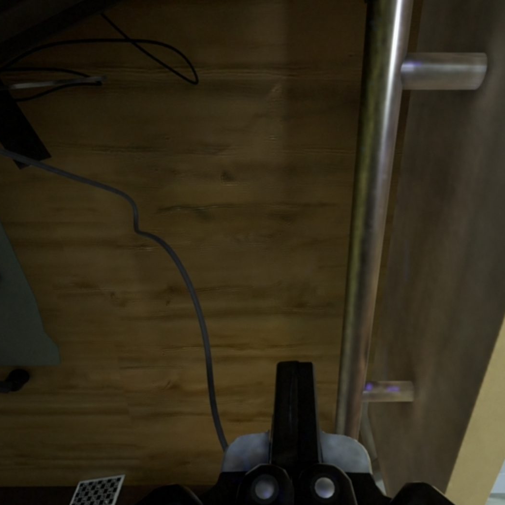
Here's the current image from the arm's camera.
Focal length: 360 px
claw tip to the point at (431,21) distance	0.149 m
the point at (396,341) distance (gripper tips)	0.090 m
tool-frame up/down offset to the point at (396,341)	down: 0.033 m
